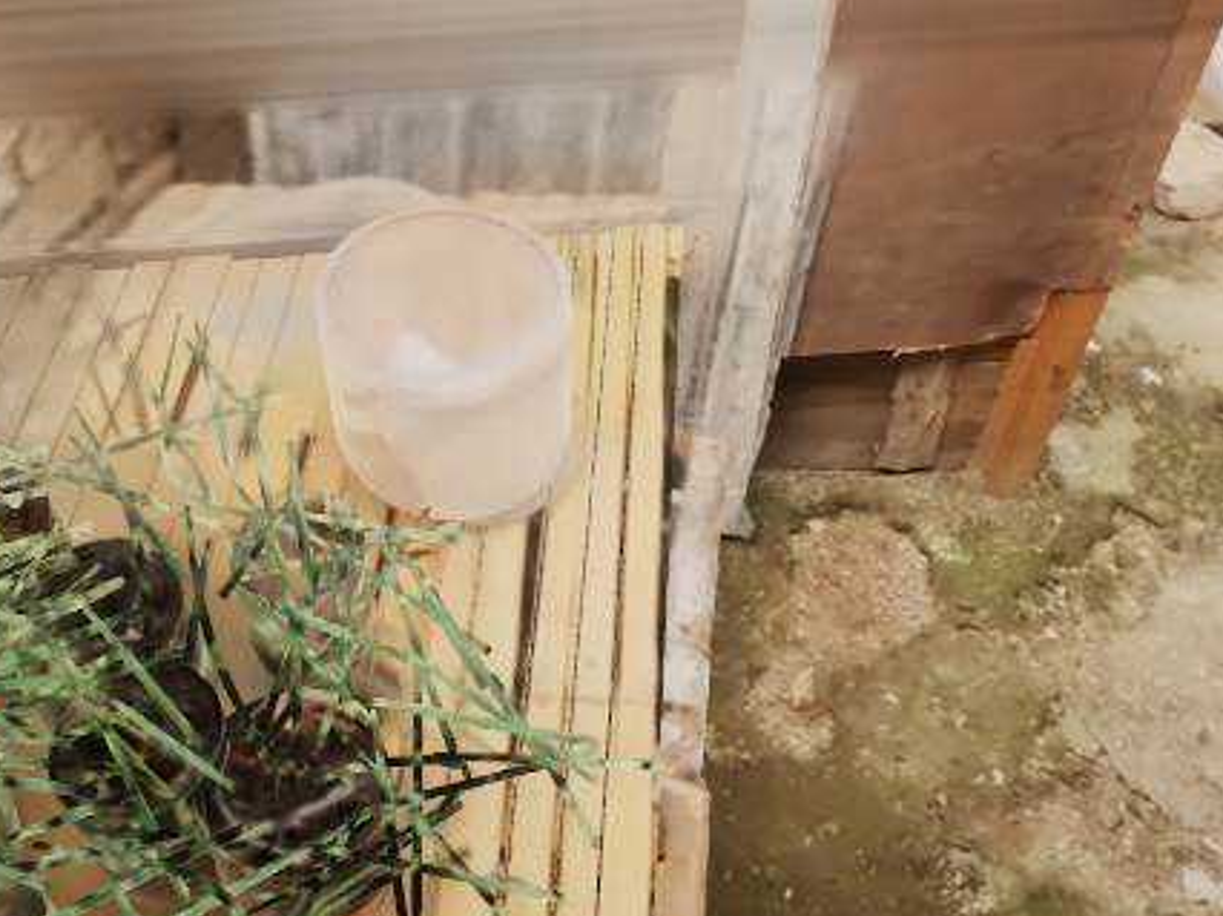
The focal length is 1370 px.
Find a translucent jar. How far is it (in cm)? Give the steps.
Pixel: (420, 354)
Opposite edges: (443, 203), (443, 519)
Size in pixels = 519 - 203 = 316 px
Actual size ~ 18.4 cm
Distance = focal length * actual size / size in pixels = 1370 * 18.4 / 316 = 79.8 cm
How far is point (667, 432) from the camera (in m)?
0.844
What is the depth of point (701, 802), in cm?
70.2
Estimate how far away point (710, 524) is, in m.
0.964
